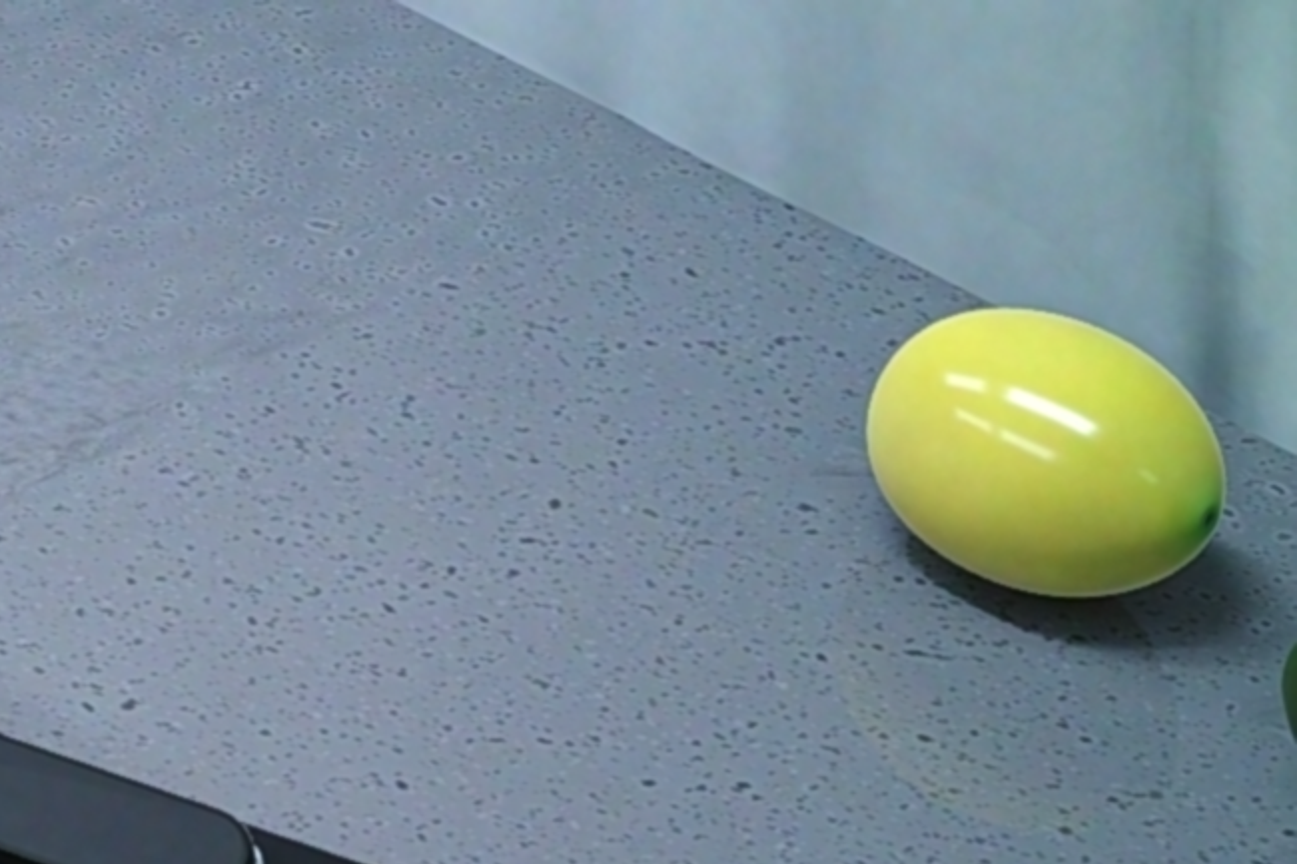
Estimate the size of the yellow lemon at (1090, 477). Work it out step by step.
Physical size ≈ 7.7 cm
Edges: (882, 373), (1211, 537)
Size in pixels = √((1211 - 882)² + (537 - 373)²) = 368 px
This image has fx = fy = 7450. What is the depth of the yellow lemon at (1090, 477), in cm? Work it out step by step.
Depth = focal length × physical size / size in pixels = 7450 × 7.7 / 368 = 155.9 cm
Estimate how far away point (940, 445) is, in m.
1.51
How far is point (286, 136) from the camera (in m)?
1.68
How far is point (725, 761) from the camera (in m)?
1.48
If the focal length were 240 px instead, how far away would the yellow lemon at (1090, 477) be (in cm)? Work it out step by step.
Depth = focal length × physical size / size in pixels = 240 × 7.7 / 368 = 5.0 cm
